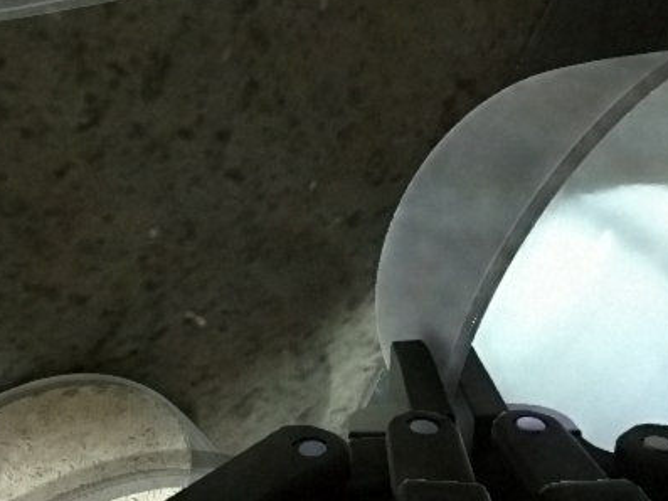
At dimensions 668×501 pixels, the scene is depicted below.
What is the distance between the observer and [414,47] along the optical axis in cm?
28.3

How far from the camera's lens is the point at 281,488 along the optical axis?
0.10 metres

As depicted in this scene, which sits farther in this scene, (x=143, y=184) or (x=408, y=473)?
(x=143, y=184)

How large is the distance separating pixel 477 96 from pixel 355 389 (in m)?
0.14

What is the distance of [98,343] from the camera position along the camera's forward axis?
0.877 feet

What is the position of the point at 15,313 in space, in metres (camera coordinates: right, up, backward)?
(-0.104, -0.021, -0.245)

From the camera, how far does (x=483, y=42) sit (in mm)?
300

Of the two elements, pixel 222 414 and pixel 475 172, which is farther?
pixel 222 414

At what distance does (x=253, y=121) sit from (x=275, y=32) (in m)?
0.03

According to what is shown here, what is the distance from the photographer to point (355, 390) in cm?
35.7

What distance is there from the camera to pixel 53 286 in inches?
9.75

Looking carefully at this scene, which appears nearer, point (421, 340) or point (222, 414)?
point (421, 340)

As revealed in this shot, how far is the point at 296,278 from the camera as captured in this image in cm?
30.4

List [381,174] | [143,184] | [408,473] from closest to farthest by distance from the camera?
[408,473], [143,184], [381,174]

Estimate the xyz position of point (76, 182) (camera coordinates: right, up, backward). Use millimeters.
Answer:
(-81, 21, -236)

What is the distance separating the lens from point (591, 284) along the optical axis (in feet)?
0.84

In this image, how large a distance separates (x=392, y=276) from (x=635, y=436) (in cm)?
7.3

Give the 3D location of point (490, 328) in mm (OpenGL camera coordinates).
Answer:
(51, -26, -251)

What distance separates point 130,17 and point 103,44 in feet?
0.04

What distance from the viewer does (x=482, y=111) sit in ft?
0.60

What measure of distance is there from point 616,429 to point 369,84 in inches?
5.71

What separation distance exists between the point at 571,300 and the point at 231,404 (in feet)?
0.47

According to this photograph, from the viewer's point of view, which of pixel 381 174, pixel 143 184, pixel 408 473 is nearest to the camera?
pixel 408 473
